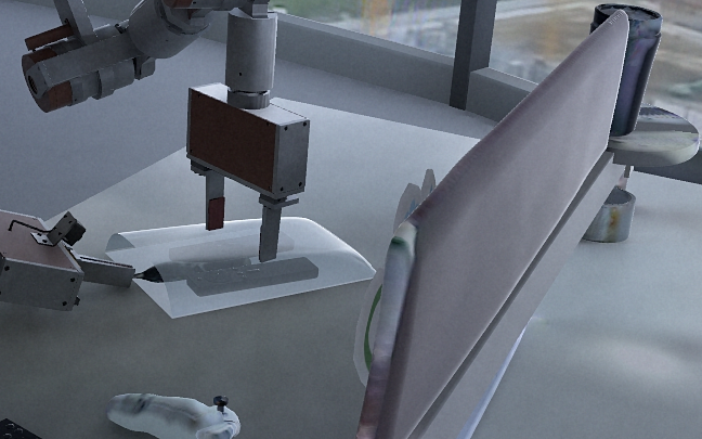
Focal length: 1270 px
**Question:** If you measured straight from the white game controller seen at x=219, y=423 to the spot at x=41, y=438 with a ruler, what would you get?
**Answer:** 0.15 meters

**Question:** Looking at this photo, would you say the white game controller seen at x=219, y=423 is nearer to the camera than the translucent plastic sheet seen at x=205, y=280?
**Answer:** yep

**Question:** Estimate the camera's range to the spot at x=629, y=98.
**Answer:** 1.53 meters

